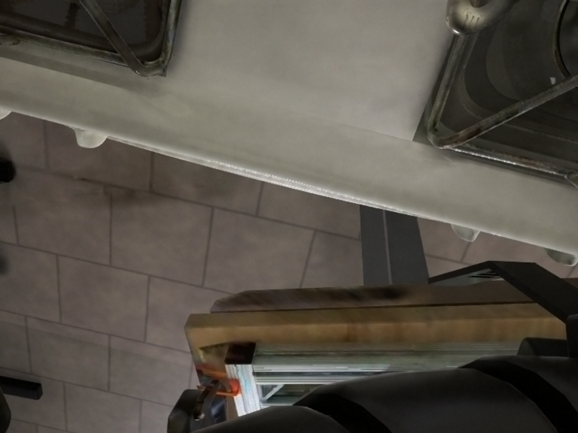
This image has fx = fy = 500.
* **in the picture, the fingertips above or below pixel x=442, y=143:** Below
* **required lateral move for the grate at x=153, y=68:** Left
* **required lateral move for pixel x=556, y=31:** Right
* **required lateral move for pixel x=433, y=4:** Right
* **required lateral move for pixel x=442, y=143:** Right
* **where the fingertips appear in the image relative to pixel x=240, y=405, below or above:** Above
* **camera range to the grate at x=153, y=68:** 0.325 meters
